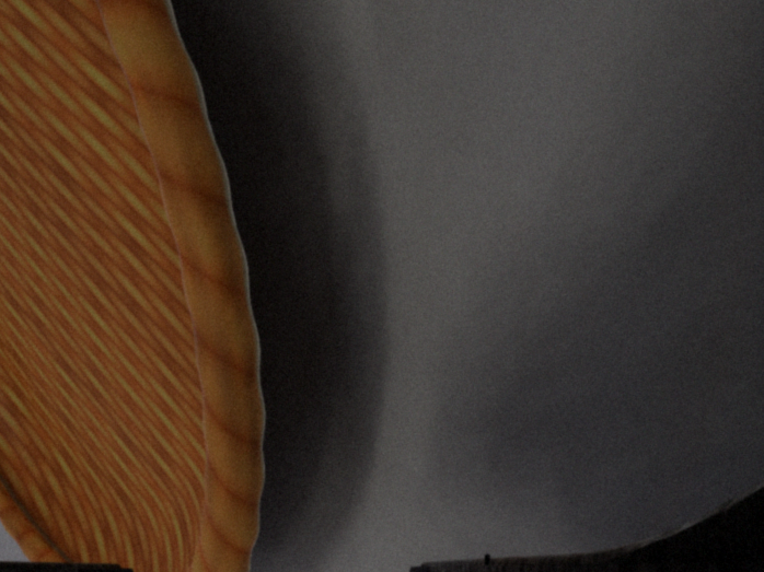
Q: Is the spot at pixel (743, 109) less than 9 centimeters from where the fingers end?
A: yes
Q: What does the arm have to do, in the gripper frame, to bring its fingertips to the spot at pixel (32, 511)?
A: left: 7.1 centimeters; down: 7.7 centimeters; forward: 10.2 centimeters
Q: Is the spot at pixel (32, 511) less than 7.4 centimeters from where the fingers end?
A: no
